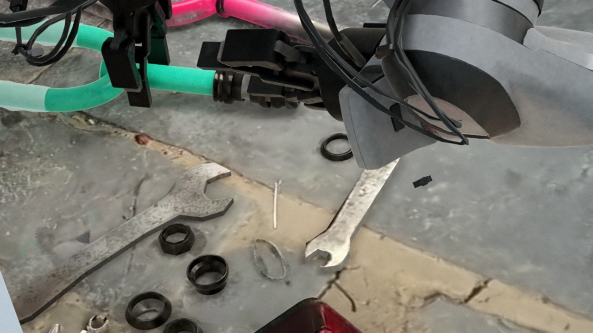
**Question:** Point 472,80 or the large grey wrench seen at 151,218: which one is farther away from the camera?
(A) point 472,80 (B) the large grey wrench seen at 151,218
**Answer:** B

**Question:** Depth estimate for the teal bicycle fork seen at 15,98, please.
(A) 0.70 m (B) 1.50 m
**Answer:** B

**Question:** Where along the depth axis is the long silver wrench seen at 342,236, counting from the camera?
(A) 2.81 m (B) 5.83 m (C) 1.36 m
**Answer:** C

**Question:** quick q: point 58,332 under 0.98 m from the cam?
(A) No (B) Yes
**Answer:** A

